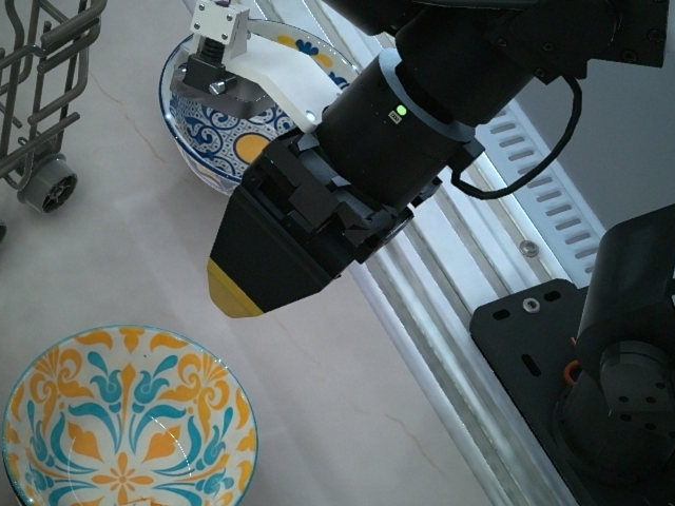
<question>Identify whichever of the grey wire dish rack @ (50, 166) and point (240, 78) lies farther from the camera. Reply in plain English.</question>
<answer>Of the grey wire dish rack @ (50, 166) and point (240, 78), the one with the larger depth is the grey wire dish rack @ (50, 166).</answer>
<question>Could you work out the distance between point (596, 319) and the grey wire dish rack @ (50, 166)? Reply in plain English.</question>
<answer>The distance separating point (596, 319) and the grey wire dish rack @ (50, 166) is roughly 313 millimeters.</answer>
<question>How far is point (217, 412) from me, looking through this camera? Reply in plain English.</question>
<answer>Measured from the camera, point (217, 412) is 926 millimeters away.</answer>
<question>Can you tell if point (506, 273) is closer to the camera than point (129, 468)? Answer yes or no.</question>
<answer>No.</answer>
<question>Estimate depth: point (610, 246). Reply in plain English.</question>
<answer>Relative to the camera, point (610, 246) sits at a depth of 940 millimeters.</answer>
